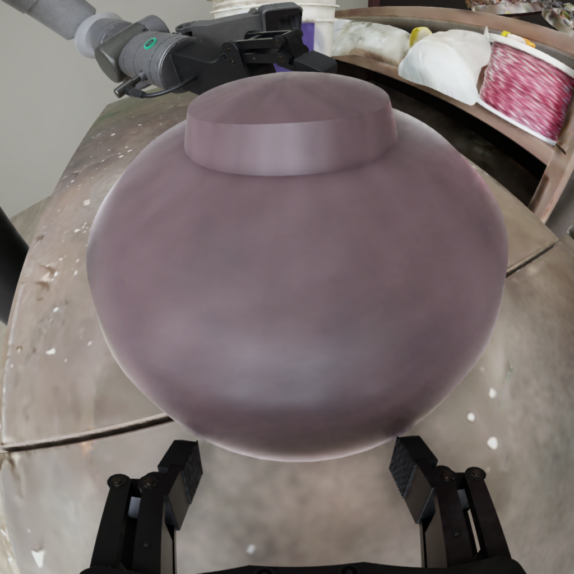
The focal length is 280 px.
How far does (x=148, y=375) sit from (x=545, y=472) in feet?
0.63

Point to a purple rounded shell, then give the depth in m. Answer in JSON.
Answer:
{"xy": [311, 281], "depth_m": 0.053}

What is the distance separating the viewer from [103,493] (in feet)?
0.29

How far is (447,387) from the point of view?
0.06m

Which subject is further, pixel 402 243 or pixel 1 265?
pixel 1 265

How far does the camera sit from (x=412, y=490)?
68 millimetres

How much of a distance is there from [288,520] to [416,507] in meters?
0.05

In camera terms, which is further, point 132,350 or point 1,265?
point 1,265

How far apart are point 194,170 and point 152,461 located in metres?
0.12

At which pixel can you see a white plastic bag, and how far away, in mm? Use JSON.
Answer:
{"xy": [438, 57], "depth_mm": 193}

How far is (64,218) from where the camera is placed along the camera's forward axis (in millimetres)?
214

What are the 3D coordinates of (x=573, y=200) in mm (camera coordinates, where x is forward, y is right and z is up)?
(253, 431, 129)

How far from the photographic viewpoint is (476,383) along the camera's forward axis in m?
0.12

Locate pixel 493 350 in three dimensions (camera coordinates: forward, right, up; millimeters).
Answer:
(129, 119, -37)

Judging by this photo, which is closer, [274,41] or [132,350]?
[132,350]

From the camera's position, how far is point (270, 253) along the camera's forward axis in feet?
0.18

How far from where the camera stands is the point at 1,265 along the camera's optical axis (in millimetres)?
246

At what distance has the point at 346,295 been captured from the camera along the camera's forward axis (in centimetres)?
5.3

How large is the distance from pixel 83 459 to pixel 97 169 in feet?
1.04
